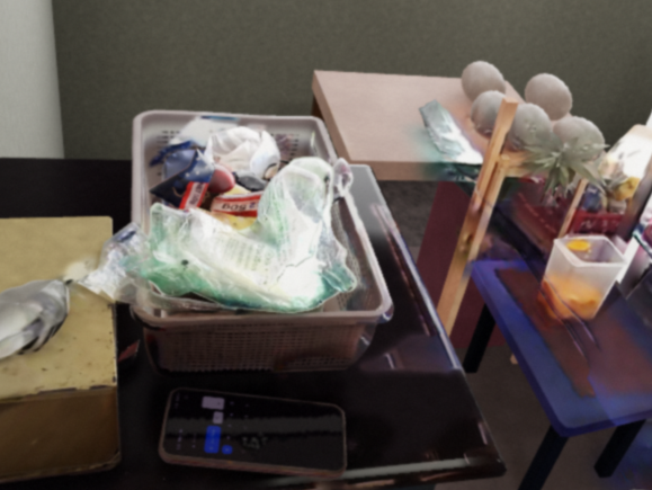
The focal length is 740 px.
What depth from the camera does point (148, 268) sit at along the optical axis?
0.65m

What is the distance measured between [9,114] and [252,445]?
4.509 ft

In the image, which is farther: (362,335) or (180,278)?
(362,335)

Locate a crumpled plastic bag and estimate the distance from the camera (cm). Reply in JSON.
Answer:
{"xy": [206, 263], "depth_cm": 64.8}

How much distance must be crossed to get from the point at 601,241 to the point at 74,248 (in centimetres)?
165.4

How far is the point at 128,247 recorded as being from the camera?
2.255ft

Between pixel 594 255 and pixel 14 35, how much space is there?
1.61 m

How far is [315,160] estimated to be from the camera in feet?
2.85

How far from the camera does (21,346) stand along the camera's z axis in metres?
0.58

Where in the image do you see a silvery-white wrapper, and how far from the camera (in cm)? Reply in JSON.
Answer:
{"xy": [12, 326], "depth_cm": 58.1}

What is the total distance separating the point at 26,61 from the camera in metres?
2.00

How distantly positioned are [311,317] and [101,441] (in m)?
0.20

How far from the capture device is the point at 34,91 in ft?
7.03

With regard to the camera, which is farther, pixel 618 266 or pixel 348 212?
pixel 618 266

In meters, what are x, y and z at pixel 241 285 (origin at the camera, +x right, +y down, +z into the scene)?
(-0.075, 0.036, 0.654)

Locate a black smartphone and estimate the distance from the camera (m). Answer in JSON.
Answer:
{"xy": [198, 426], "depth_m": 0.653}

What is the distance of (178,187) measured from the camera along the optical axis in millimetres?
783

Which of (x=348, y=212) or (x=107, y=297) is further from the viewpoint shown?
(x=348, y=212)

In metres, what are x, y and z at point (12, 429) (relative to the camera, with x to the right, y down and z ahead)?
(-0.242, 0.143, 0.573)

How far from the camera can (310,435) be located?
66.8cm
